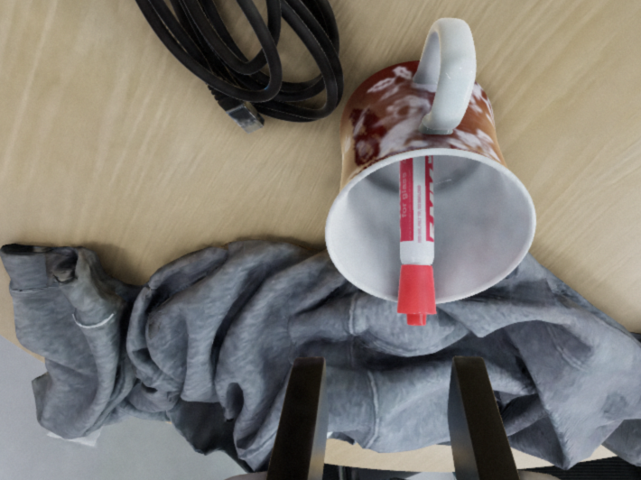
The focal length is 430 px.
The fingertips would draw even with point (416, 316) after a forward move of eight centimetres.
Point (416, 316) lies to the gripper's right.
